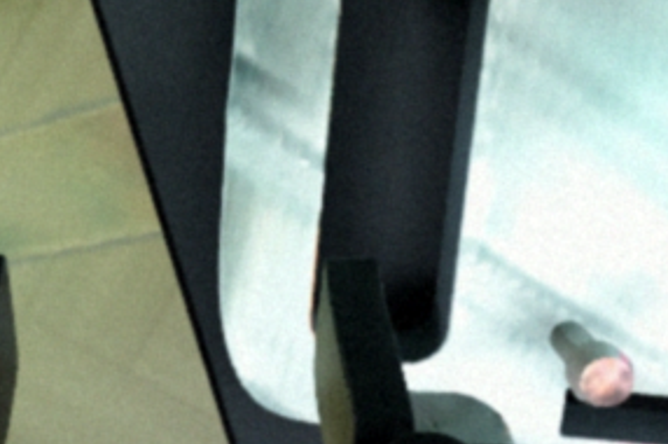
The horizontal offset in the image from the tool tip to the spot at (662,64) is 93 mm to the right.
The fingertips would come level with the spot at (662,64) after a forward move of 53 mm.
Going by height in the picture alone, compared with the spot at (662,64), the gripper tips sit lower.
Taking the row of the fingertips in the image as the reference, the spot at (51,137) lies above it.
